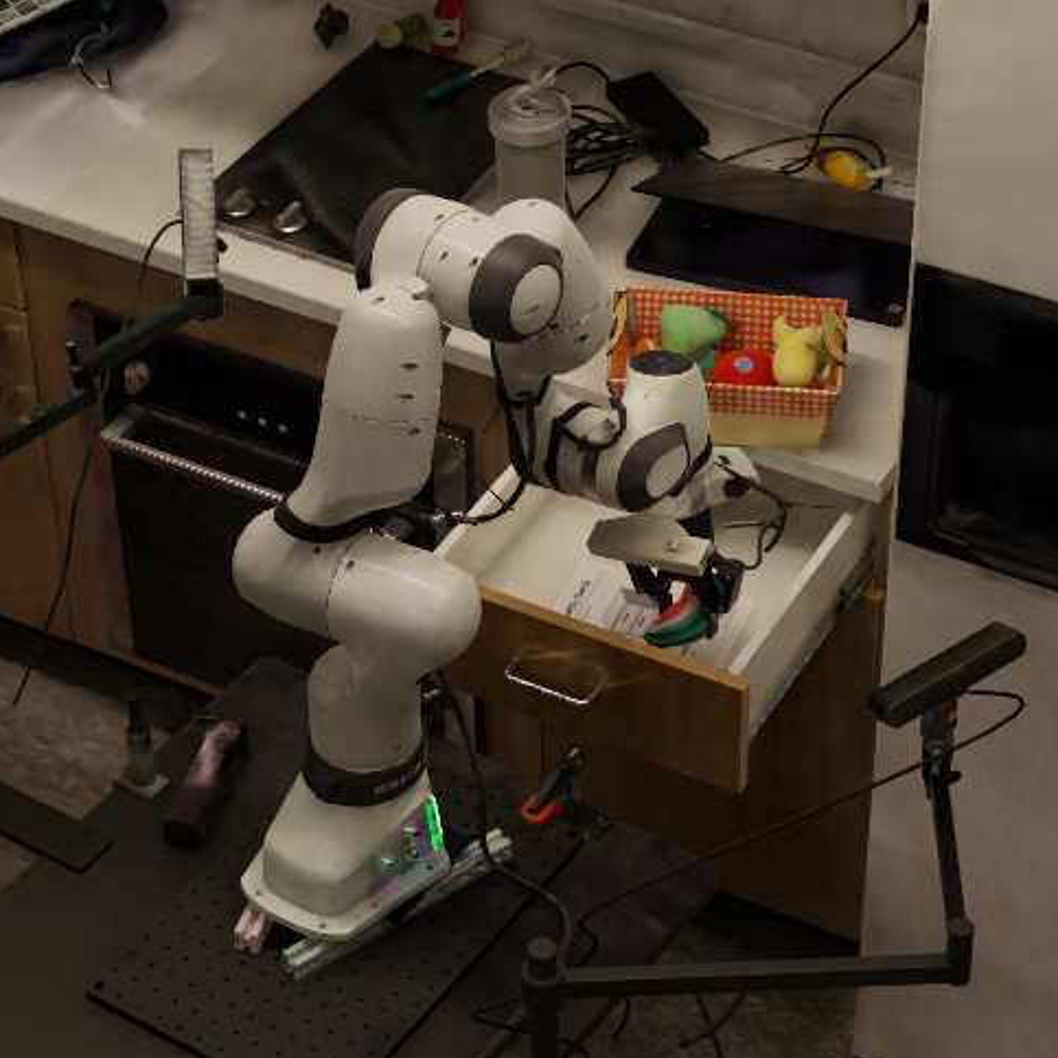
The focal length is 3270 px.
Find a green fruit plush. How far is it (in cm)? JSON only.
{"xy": [677, 338], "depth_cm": 372.8}
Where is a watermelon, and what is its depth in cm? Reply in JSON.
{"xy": [662, 631], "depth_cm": 356.2}
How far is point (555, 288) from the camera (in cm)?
304.3
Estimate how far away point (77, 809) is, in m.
4.52
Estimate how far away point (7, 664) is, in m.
4.75
